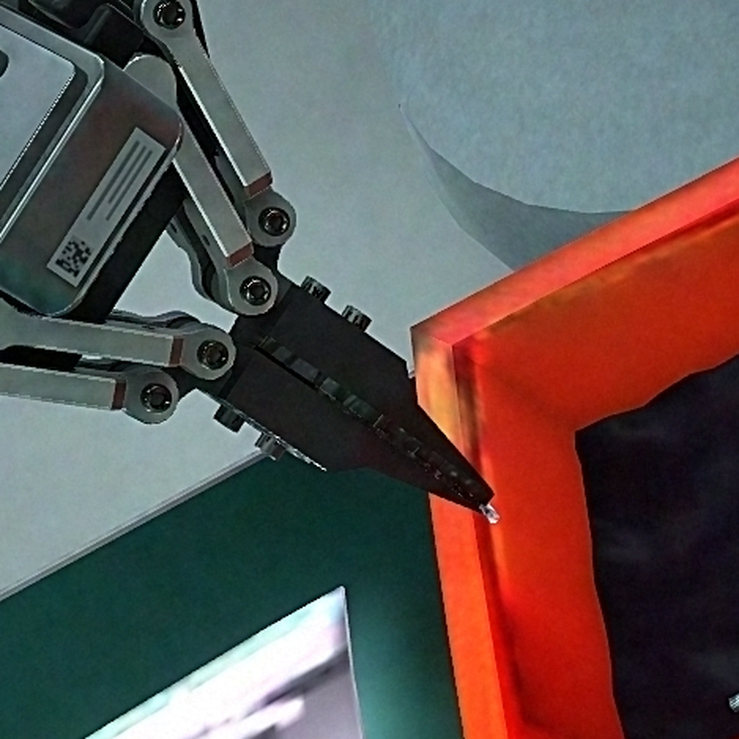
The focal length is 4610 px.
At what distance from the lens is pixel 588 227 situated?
1.686 m

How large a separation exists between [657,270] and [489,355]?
0.134 feet

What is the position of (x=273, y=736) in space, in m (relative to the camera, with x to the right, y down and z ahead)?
(-0.021, 0.079, 0.991)

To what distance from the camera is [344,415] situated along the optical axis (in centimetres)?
86.5

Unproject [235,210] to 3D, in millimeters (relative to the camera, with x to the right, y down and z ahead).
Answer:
(-25, -30, 864)

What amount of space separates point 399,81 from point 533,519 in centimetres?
83.8

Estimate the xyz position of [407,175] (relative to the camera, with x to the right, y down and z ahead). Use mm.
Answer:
(17, -88, 2098)

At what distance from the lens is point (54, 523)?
2.130 meters

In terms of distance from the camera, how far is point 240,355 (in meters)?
0.863

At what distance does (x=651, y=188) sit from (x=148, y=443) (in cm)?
50.7

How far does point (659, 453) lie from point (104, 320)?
153mm

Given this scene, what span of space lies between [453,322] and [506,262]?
31.56 inches

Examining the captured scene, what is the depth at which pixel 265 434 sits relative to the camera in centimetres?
87.0

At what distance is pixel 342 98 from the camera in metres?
2.142

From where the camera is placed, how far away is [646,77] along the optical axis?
5.474 feet

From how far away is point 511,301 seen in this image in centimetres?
93.3

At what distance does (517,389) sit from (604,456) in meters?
0.024

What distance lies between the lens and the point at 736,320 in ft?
3.089
